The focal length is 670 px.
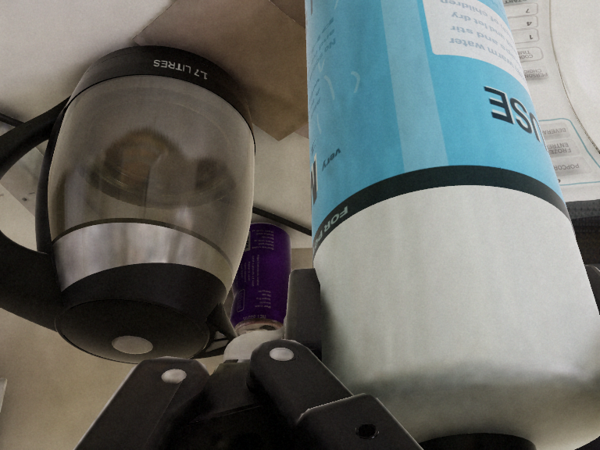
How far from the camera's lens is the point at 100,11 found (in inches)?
20.02

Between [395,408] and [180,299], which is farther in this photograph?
[180,299]

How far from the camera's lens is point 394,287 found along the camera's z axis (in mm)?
129

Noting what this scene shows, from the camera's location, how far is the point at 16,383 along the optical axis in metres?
0.710

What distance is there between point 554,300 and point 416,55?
0.068 m

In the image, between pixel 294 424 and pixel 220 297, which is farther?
pixel 220 297

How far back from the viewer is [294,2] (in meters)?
0.502

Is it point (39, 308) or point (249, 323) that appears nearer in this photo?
point (39, 308)

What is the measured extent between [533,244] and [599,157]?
8.73 inches

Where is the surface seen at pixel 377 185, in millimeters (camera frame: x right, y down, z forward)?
(17, -8, 144)

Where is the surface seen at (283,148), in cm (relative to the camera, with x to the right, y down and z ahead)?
(-1.6, -7.3, 63.8)

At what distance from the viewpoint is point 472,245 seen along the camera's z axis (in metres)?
0.128

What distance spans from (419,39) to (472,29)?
0.049 feet

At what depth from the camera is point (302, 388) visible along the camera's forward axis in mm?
108

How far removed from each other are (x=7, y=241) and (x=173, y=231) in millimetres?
115

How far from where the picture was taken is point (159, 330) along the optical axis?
44.9 cm

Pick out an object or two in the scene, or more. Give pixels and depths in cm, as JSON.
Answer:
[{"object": "glass electric kettle", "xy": [184, 165], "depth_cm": 46.7}, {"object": "black power cord", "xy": [301, 228], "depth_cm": 73.8}]

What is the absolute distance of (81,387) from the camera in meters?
0.704
